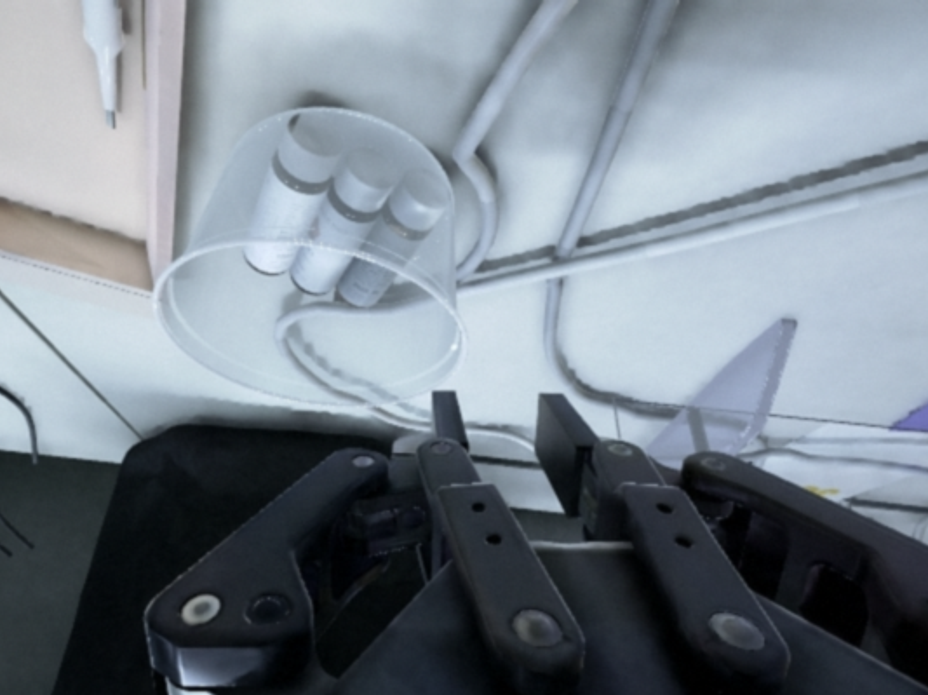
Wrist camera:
The clear plastic cup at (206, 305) is located 0.13 m from the end effector's fingertips.
From the current fingertip position, the grey cable at (631, 87) is reached by moving 0.04 m right, 0.10 m up and 0.03 m forward.
Right now, pixel (676, 324) is 0.18 m from the gripper tips.
